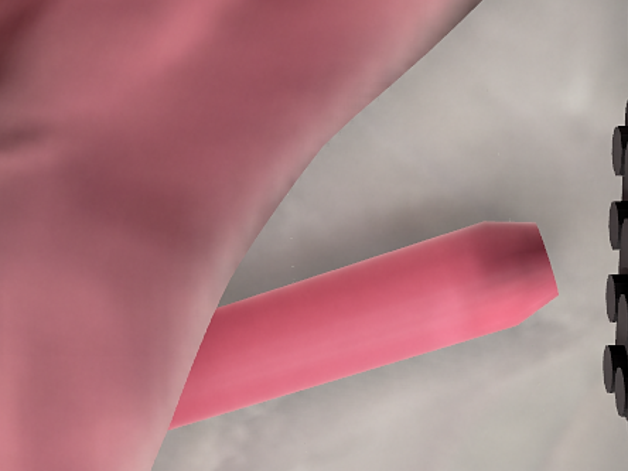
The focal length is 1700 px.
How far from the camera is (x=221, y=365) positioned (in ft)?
0.494

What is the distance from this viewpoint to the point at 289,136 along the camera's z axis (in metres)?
0.122

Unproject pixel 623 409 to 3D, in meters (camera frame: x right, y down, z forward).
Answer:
(0.019, 0.011, 0.105)

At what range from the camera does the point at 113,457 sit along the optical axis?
0.415 feet

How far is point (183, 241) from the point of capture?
12.2 centimetres

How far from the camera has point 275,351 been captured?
150 millimetres

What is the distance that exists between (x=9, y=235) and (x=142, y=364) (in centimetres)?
1.3

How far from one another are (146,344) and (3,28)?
0.026 metres

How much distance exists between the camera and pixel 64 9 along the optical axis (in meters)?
0.126

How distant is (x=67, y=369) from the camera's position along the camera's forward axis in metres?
0.124

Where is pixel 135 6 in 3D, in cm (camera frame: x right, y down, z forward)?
(-1.3, -1.7, 12.5)

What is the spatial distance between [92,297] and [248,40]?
22mm

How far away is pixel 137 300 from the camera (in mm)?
123

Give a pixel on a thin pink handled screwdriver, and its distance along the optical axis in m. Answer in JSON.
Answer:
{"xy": [436, 307], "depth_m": 0.149}

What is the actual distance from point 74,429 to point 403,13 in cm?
3.9
